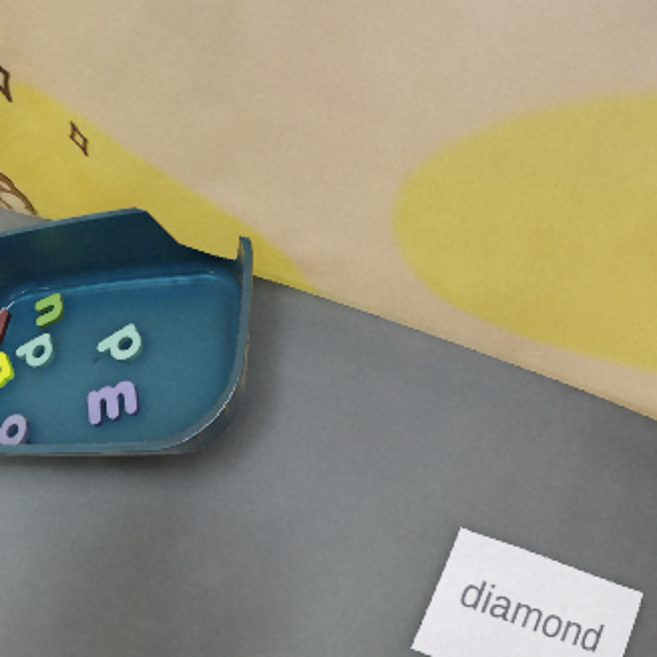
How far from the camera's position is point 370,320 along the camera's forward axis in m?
0.37

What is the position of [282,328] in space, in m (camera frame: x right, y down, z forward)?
(-0.032, 0.000, 0.372)

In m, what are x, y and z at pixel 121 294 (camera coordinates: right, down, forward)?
(-0.158, -0.029, 0.393)

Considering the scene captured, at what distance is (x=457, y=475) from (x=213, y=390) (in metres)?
0.17

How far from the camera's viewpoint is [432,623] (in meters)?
0.27

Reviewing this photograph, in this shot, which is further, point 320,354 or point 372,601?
point 320,354

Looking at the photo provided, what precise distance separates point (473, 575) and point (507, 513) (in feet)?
0.15

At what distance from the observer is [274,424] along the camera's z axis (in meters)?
0.34

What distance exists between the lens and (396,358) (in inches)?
14.01

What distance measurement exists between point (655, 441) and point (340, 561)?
0.23 meters

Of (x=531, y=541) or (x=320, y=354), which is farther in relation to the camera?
(x=320, y=354)

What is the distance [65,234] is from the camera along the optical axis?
1.185 ft

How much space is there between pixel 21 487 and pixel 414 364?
29.3 centimetres

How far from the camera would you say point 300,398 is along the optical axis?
348mm

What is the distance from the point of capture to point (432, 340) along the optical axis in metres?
0.36

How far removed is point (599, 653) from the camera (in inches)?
10.00
